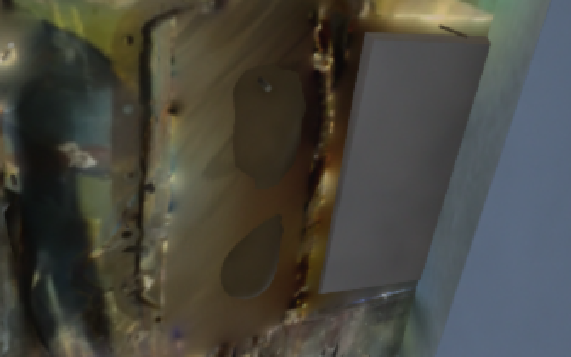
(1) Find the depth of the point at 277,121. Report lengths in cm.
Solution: Around 54.3 centimetres.
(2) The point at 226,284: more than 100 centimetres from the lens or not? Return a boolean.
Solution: False
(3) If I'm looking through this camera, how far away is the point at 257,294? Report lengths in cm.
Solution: Around 63.9 centimetres.
